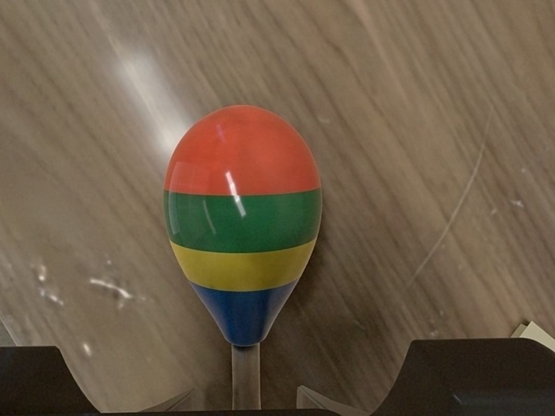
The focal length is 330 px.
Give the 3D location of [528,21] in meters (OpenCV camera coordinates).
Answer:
(0.117, -0.087, 0.164)

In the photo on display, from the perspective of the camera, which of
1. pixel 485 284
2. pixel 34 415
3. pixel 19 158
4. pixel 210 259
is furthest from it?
pixel 485 284

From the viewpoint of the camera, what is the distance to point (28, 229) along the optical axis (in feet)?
0.482

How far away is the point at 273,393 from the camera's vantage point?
15.9 cm

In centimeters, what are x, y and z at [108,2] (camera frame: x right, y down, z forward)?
(-7.7, -9.4, 14.7)

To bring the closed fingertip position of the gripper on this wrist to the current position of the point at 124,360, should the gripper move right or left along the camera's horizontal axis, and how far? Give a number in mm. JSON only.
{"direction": "left", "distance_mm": 59}

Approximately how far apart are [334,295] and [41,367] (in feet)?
0.434

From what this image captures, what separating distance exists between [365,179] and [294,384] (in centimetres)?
10.3

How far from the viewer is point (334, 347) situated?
6.33 inches

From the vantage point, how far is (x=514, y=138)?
0.541 feet

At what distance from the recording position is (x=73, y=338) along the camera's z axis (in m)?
0.150

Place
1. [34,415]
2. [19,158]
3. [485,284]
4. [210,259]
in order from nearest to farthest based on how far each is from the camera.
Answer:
[34,415]
[210,259]
[19,158]
[485,284]

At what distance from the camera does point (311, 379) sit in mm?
160

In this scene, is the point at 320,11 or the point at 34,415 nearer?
the point at 34,415

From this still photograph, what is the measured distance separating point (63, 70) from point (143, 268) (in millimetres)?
97

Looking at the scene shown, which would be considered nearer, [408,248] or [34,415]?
[34,415]

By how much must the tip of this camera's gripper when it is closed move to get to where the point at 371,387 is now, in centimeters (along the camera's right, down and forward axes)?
(5.8, 0.4, 1.8)

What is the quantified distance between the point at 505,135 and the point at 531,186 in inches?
1.07

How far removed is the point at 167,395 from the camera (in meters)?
0.155

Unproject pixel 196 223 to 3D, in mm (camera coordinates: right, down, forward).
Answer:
(-25, 5, 99)

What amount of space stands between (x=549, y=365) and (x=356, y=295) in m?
0.117

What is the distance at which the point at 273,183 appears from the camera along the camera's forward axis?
0.098m

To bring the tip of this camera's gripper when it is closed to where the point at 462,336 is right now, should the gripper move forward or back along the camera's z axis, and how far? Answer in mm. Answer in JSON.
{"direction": "forward", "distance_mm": 21}

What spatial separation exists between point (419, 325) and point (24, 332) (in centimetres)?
18.6

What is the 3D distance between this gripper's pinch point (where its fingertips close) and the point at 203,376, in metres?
0.025

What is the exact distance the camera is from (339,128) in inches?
6.21

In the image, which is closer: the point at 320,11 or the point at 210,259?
the point at 210,259
